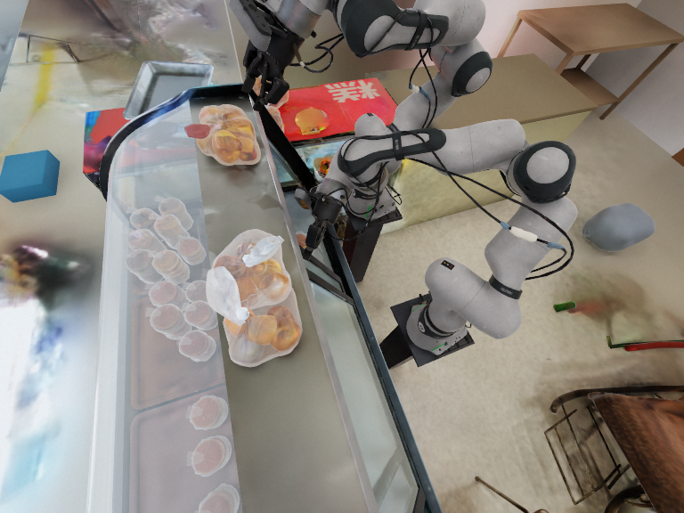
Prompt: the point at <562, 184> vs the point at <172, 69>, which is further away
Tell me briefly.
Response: Looks like the point at <172, 69>.

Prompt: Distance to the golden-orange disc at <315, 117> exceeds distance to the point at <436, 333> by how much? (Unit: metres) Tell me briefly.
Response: Roughly 0.408 m.

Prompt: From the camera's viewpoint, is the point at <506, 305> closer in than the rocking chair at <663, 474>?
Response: yes

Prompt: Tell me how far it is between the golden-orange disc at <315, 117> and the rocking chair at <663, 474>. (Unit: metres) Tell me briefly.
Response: It's about 2.144 m.

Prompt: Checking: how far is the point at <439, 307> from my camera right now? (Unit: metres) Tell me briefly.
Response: 0.767 m or so.

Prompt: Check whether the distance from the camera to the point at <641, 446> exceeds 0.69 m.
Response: yes

